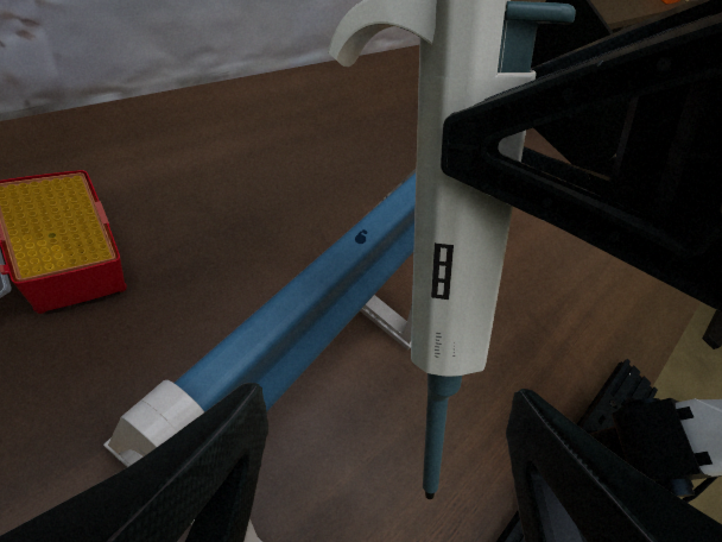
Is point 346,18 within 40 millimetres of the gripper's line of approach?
Nope
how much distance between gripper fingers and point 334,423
391 millimetres
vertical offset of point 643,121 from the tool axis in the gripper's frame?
52 millimetres up
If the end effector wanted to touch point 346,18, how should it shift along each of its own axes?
12 millimetres left, then 78 millimetres up, then 56 millimetres forward
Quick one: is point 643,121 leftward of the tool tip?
Nope
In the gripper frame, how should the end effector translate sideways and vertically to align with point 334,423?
61 millimetres left, then 286 millimetres down
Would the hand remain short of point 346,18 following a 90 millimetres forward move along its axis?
Nope
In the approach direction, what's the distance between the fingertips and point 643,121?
67 millimetres
